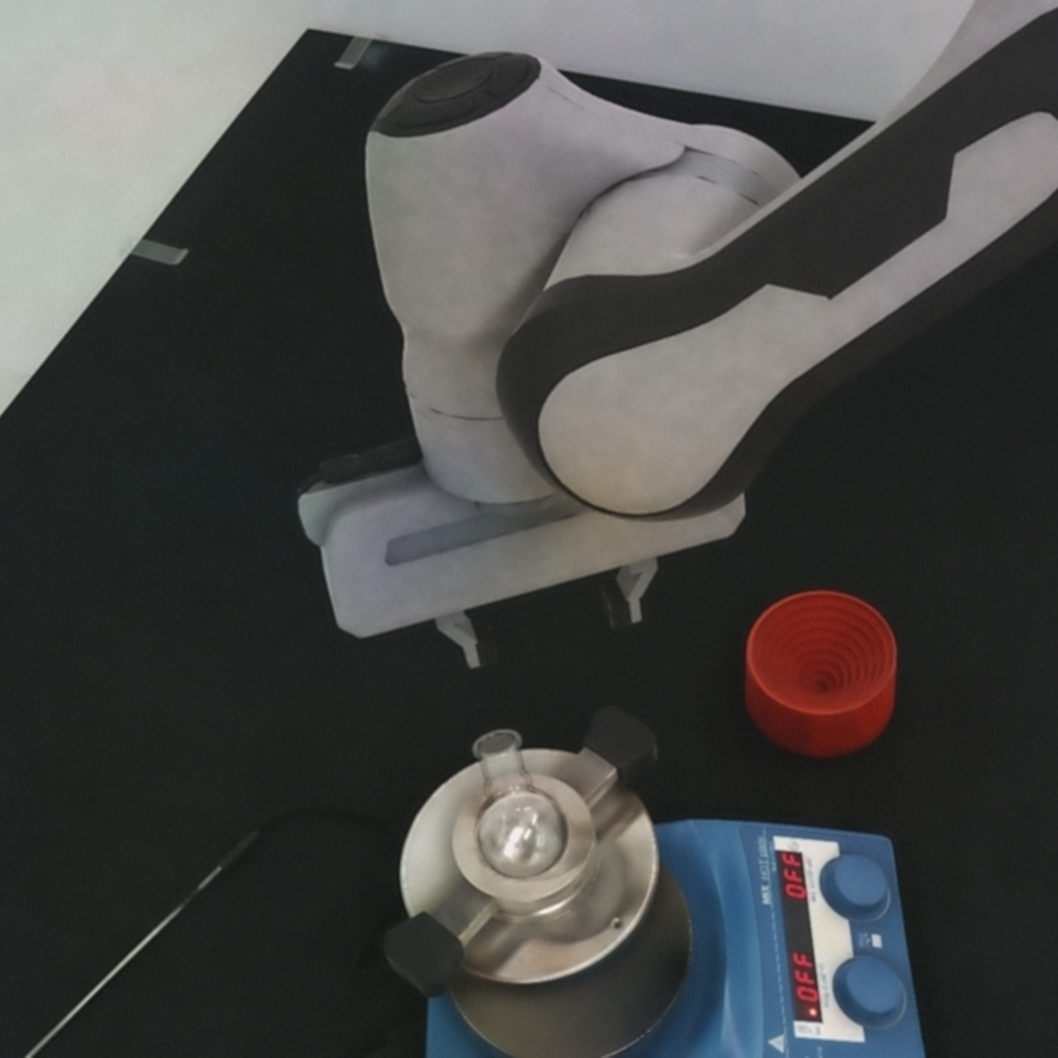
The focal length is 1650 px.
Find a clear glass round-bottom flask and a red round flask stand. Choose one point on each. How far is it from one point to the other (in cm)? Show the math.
Clear glass round-bottom flask: pixel (508, 832), depth ~ 86.9 cm
Red round flask stand: pixel (837, 692), depth ~ 105.8 cm
Gap in the image plane ~ 21.1 cm
Depth gap = 105.8 - 86.9 = 18.9 cm
Straight-line distance = sqrt(gap in the image plane**2 + depth gap**2) = sqrt(21.1**2 + 18.9**2) = 28.3 cm
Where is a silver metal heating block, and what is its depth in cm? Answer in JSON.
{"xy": [515, 938], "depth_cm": 88.4}
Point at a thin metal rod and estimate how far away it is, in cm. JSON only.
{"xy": [78, 1007], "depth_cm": 97.6}
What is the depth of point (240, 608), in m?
1.16
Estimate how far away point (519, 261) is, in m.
0.64
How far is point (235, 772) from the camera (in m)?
1.08
